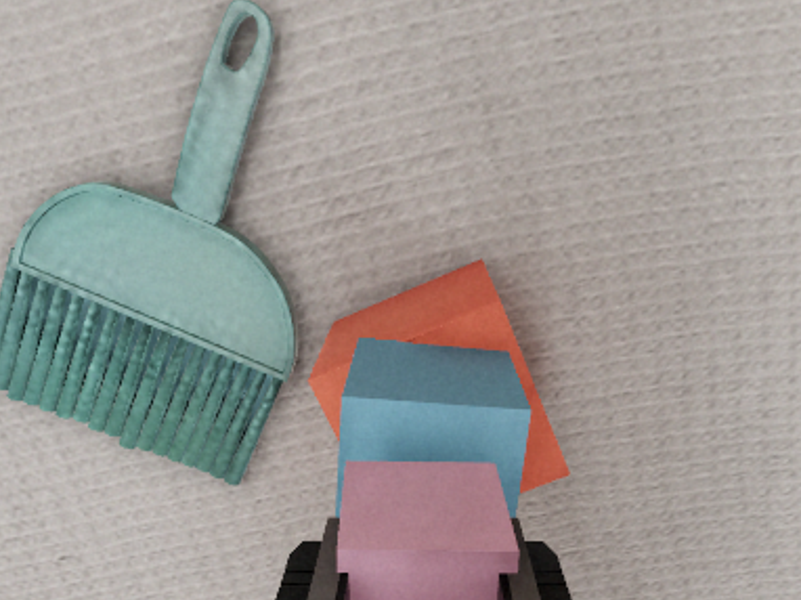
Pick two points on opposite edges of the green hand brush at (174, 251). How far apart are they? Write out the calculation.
Physical size ≈ 18.5 cm
Opposite edges: (103, 429), (269, 17)
Size in pixels = √((269 − 103)² + (429 − 17)²) = 444 px
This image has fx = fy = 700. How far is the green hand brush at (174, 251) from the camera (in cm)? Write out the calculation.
Depth = focal length × physical size ÷ size in pixels = 700 × 18.5 ÷ 444 = 29.2 cm
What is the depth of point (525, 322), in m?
0.30
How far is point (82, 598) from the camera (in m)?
0.35
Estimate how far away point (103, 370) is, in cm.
30.2
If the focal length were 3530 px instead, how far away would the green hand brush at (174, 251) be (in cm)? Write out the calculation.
Depth = focal length × physical size ÷ size in pixels = 3530 × 18.5 ÷ 444 = 147.1 cm
